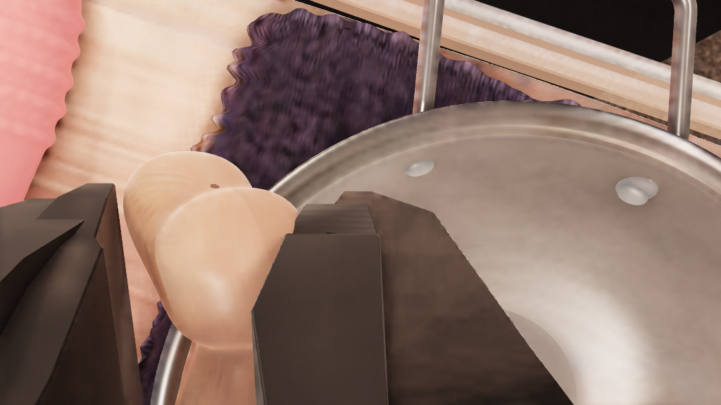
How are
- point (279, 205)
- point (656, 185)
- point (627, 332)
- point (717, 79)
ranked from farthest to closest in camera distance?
point (717, 79), point (627, 332), point (656, 185), point (279, 205)

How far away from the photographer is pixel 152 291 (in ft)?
0.48

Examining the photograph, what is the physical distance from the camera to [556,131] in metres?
0.10

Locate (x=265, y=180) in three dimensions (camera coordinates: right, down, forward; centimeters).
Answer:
(-1.6, -0.4, 13.3)

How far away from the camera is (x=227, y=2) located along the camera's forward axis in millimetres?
147

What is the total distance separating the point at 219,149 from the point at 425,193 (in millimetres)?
37

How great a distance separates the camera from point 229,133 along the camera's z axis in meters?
0.14

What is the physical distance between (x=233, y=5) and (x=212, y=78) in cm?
1.4

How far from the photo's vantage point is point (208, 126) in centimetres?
14.6

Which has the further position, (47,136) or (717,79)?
(717,79)

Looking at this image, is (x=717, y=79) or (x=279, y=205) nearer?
(x=279, y=205)

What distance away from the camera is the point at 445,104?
133mm

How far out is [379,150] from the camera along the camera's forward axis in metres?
0.10

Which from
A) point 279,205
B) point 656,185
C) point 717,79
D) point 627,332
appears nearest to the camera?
point 279,205

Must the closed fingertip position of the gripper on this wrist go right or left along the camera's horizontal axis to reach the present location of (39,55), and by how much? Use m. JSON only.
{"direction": "left", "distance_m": 0.042}

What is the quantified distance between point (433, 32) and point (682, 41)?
0.108 ft

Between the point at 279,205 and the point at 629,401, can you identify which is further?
the point at 629,401

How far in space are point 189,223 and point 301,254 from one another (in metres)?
0.01

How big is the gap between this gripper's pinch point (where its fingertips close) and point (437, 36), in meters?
0.05

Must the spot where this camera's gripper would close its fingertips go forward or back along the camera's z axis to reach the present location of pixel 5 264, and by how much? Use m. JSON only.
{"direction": "back", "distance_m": 0.021}

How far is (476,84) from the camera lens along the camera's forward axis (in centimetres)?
13.4

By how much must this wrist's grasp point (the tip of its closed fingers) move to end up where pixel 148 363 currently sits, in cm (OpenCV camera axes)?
(-2.4, 1.8, 6.2)

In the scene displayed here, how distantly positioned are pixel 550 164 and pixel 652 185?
0.01m

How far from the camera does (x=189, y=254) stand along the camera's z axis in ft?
0.19

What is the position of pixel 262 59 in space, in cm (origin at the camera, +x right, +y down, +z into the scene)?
(-1.6, -2.4, 13.5)

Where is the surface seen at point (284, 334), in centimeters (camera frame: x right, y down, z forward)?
(-0.4, 0.7, 4.4)

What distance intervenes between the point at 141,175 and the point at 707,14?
14.29 inches
